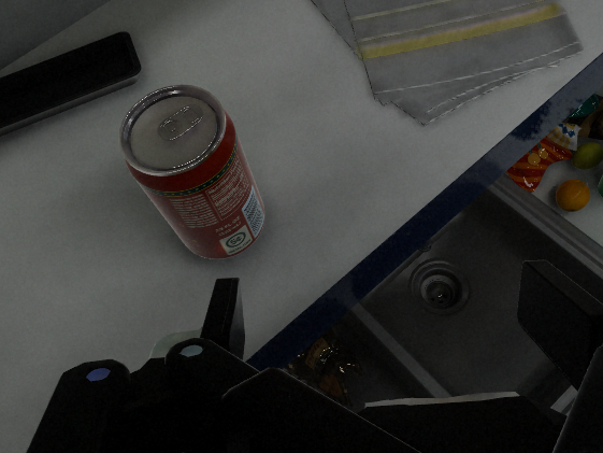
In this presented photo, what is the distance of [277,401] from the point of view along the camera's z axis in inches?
3.47

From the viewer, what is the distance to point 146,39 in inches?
17.10

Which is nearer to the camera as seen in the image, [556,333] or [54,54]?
[556,333]

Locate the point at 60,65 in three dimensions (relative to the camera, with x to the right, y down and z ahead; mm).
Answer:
(-194, -130, 419)

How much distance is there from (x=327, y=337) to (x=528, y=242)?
0.45m

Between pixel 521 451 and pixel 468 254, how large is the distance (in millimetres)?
1096

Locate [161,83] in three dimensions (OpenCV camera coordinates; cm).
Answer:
(-11.0, -11.3, 41.0)

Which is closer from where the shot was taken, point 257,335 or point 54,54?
point 257,335

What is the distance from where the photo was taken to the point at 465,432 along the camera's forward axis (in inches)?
3.53

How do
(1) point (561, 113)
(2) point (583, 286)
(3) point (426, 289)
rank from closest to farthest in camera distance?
(1) point (561, 113) → (2) point (583, 286) → (3) point (426, 289)

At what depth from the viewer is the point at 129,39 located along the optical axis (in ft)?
1.36

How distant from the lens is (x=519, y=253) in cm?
109.4

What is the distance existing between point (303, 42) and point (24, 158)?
23.2cm

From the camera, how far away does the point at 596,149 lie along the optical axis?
3.305 feet

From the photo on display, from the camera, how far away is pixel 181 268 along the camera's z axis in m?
0.34

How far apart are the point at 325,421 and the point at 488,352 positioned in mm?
1043

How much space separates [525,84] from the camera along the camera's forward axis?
14.52 inches

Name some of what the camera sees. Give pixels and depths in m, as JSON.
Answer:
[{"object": "green fruit", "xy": [587, 153], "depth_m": 1.007}, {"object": "grey striped rectangle", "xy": [413, 48], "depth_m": 0.393}, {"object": "red soda can", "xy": [206, 189], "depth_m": 0.257}, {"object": "narrow black box", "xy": [112, 60], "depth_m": 0.423}, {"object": "snack bag", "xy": [558, 136], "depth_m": 1.024}]
